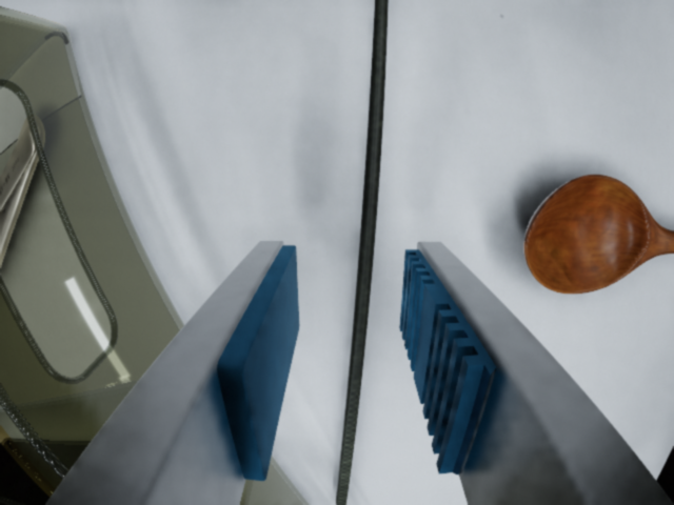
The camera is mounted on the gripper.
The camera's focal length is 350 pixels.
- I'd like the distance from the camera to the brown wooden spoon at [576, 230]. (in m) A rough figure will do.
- 0.11 m
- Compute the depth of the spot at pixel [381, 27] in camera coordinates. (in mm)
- 88 mm
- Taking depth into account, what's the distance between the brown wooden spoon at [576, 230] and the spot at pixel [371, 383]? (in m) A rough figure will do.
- 0.10 m
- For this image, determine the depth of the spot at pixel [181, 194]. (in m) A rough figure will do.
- 0.11 m
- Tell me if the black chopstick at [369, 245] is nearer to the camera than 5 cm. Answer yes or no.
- no
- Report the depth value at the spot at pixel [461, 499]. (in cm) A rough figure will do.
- 16 cm
